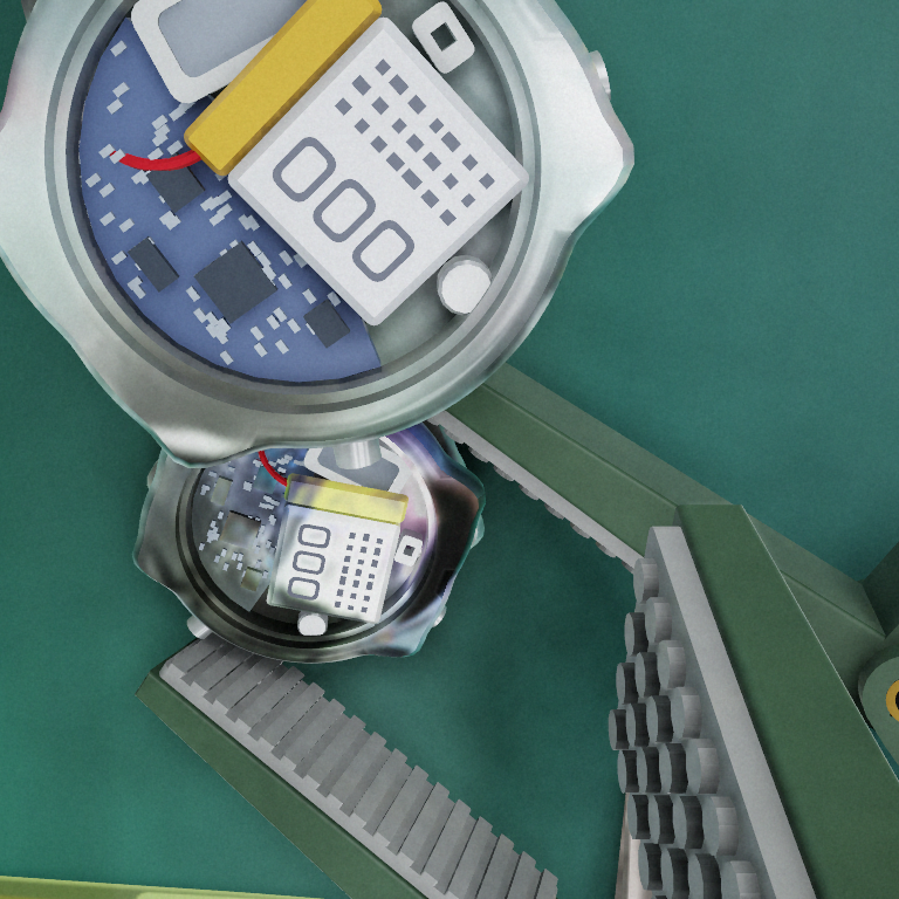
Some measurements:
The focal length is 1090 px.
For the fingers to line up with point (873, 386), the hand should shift 0.09 m right.
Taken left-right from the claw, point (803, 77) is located 0.07 m right.
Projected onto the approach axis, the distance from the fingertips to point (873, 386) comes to 0.08 m.
